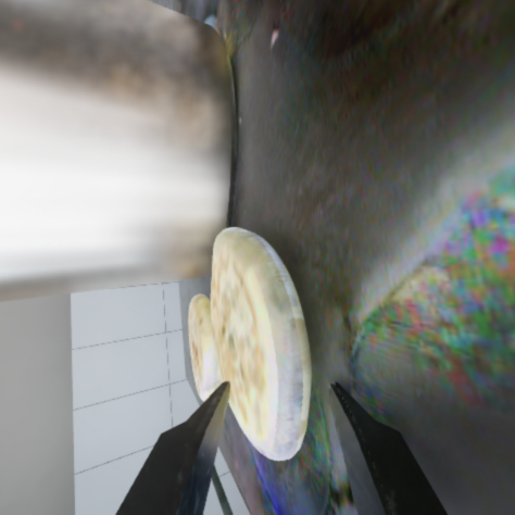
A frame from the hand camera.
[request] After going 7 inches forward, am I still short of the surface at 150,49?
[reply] No.
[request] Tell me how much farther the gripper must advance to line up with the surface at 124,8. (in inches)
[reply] 3.5
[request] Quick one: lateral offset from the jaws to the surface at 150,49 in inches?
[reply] left by 3.4
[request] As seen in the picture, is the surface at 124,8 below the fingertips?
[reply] No.
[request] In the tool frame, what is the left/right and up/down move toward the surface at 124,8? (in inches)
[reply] left by 4.1 / up by 8.5
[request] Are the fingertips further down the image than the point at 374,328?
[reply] Yes.
